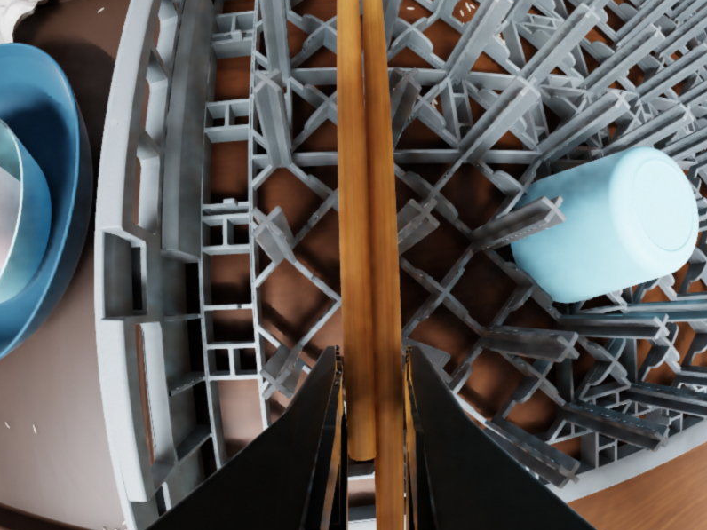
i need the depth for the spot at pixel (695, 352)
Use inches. 8.9in
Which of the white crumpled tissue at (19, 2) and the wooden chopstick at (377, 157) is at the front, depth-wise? the wooden chopstick
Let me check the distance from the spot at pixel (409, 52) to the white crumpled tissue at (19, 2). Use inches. 11.3in
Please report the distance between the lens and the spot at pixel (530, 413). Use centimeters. 23.0cm
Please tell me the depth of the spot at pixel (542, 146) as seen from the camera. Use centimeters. 22.5cm
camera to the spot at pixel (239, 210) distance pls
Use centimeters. 21.9cm
